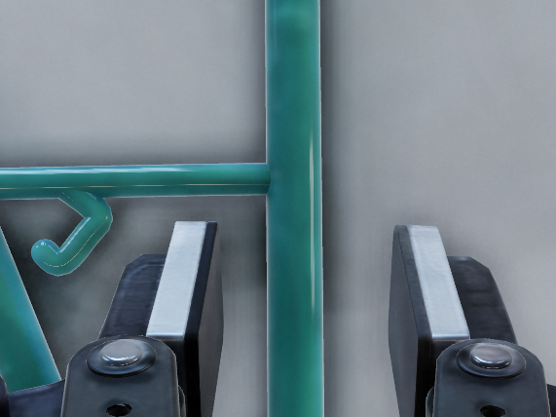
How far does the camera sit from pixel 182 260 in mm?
143

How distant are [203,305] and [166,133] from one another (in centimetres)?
5.1

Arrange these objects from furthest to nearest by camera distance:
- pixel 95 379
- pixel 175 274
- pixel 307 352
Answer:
1. pixel 307 352
2. pixel 175 274
3. pixel 95 379

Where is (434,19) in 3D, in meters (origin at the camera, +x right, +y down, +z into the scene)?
(0.027, -0.032, 0.178)

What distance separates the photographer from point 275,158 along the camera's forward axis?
0.167 meters

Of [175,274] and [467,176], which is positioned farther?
[467,176]

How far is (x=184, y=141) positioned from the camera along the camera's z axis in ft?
0.578

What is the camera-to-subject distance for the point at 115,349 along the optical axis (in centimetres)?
11.5

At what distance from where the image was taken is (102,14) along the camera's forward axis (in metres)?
0.179

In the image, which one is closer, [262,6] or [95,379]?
[95,379]

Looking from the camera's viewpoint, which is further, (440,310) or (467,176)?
(467,176)

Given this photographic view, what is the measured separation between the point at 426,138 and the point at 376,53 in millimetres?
17

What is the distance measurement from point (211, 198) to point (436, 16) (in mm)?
50

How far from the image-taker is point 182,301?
0.132 meters

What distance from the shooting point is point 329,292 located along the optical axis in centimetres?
17.3

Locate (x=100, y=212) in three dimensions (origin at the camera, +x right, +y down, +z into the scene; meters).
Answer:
(-0.029, 0.001, 0.168)

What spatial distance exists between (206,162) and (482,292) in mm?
56

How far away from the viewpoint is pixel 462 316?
128mm

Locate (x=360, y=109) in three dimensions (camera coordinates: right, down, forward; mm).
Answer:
(14, -17, 176)

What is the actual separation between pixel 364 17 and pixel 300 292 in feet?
0.164

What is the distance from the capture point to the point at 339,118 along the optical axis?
17.6 cm

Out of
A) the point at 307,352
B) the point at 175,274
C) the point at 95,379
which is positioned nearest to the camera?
the point at 95,379
